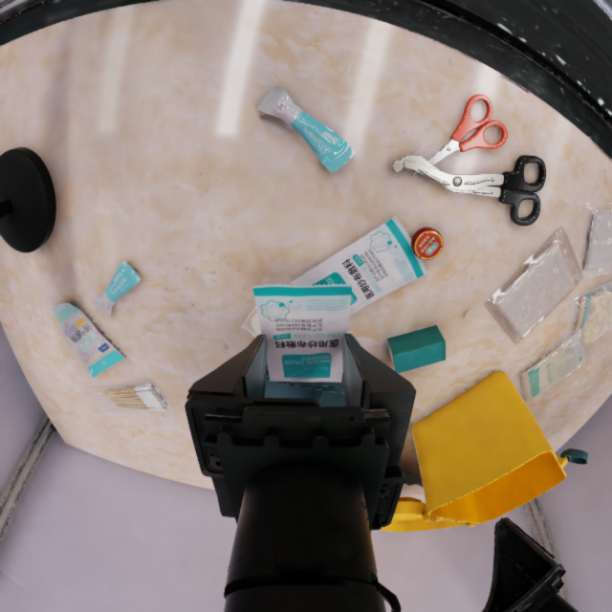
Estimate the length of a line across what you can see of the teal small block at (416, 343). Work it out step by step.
Physical span ≈ 3.4 cm
Edge pixels: (413, 331), (422, 366)
Apparent span = √((422 − 413)² + (366 − 331)²) = 36 px
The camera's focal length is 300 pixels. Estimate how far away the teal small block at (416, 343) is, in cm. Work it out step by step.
Distance = focal length × physical span ÷ apparent span = 300 × 3.4 ÷ 36 = 28.3 cm
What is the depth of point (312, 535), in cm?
7.9
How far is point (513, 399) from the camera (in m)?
0.266
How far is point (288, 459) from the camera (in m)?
0.116
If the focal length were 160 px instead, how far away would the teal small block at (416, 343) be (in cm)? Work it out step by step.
Distance = focal length × physical span ÷ apparent span = 160 × 3.4 ÷ 36 = 15.1 cm
